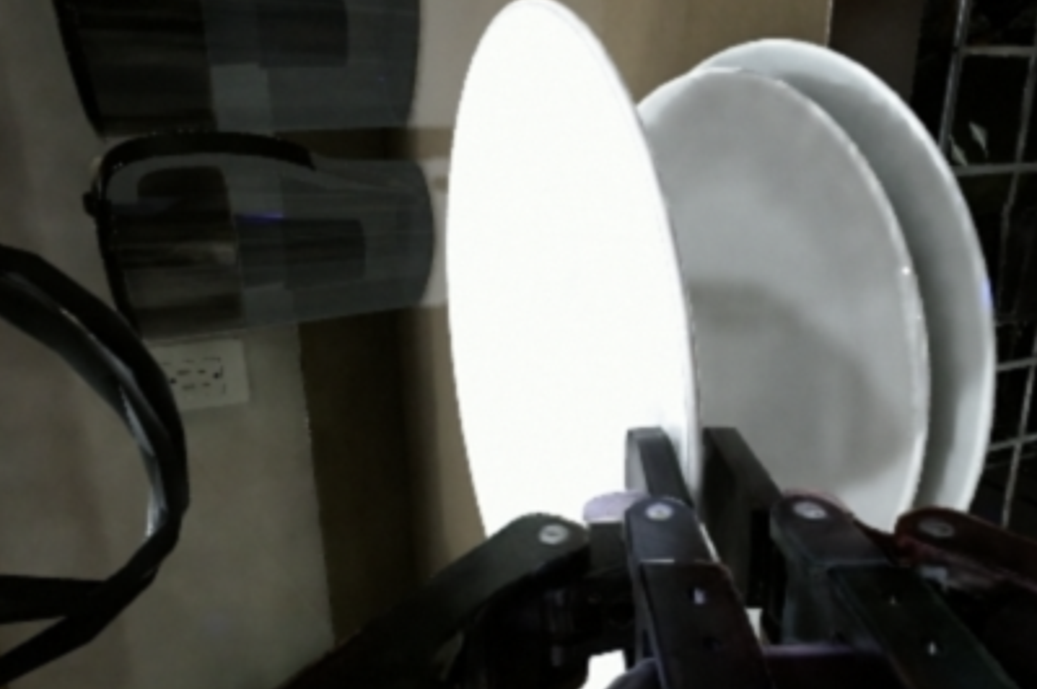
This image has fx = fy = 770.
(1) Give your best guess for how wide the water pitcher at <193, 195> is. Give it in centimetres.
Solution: 25.5
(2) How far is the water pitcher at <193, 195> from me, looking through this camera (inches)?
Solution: 23.0
